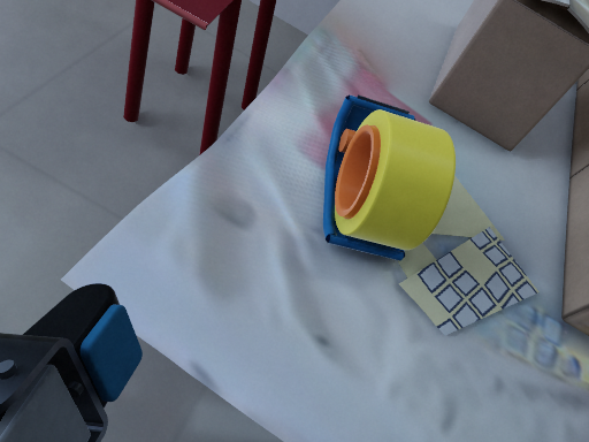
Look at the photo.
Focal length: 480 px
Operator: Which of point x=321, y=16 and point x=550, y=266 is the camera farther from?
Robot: point x=321, y=16
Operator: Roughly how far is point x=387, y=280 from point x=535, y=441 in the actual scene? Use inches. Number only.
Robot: 6.4
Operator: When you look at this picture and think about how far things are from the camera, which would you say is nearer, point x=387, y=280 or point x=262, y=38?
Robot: point x=387, y=280
